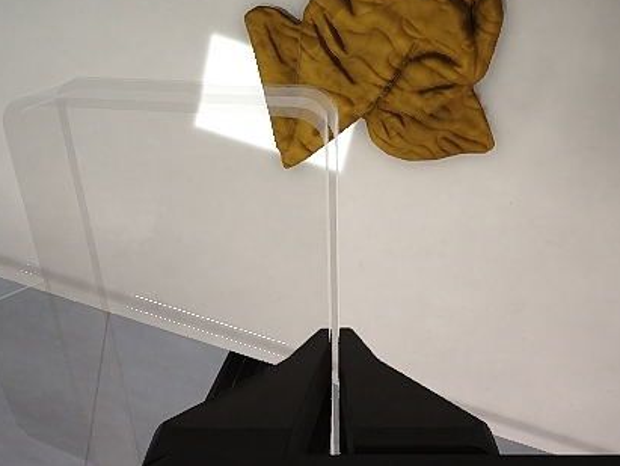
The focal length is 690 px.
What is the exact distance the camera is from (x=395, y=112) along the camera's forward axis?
358 mm

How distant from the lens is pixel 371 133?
0.37 m

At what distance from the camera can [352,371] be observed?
0.406 ft

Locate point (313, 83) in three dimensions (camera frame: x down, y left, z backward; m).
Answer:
(-0.076, -0.002, -0.345)

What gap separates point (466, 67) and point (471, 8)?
0.03 metres

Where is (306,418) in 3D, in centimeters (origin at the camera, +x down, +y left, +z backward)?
(3.0, 0.0, -11.1)

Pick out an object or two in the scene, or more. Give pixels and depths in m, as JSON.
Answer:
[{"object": "mustard-brown cloth", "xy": [376, 17], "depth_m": 0.317}]

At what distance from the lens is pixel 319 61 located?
0.34m

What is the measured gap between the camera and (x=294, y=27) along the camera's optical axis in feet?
1.15

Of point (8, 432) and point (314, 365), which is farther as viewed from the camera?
point (8, 432)

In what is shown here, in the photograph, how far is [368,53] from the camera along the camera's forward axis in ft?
1.07

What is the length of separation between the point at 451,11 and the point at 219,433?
0.889ft

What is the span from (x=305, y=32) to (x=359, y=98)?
43 mm

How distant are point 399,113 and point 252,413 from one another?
277mm

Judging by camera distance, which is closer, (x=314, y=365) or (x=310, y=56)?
(x=314, y=365)

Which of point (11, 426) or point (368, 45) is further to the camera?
point (11, 426)

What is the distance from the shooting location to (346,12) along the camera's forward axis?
0.32m

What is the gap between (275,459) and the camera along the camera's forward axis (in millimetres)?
89
